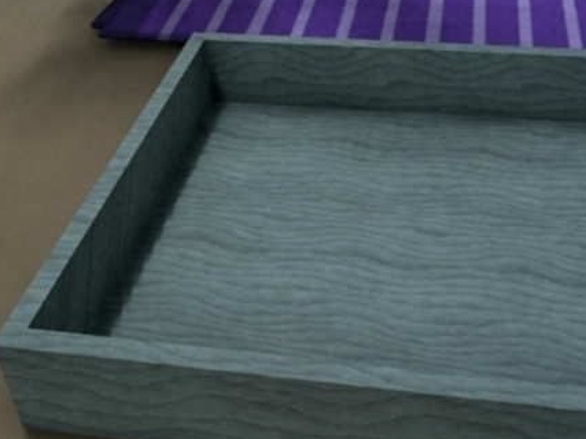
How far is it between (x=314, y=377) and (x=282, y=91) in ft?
0.694

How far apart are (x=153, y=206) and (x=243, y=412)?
0.131 meters

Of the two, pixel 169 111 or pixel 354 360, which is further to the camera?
pixel 169 111

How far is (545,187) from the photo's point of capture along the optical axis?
14.05 inches

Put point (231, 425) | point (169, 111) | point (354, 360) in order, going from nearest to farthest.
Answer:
1. point (231, 425)
2. point (354, 360)
3. point (169, 111)

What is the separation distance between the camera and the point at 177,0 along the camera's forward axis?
0.520 meters

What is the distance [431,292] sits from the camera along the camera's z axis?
31.0cm

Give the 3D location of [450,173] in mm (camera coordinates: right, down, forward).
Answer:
(70, -21, 368)

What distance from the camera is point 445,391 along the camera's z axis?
9.05 inches

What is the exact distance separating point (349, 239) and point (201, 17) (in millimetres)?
222

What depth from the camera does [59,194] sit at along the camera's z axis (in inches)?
14.97

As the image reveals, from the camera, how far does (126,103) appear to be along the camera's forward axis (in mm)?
441

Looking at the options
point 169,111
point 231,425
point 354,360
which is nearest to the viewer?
point 231,425

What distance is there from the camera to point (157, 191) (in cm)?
36.0

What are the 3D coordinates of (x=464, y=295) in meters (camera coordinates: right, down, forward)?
(0.064, 0.028, 0.308)

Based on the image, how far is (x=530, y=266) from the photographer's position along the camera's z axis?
318 millimetres

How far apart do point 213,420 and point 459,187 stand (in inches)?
6.32

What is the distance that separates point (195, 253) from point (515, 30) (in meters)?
0.242

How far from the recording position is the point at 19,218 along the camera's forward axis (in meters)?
0.367

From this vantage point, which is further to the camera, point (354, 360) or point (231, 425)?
point (354, 360)

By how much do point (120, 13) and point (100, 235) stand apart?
24.6 centimetres

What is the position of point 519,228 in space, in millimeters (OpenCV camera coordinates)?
(92, 4, 336)
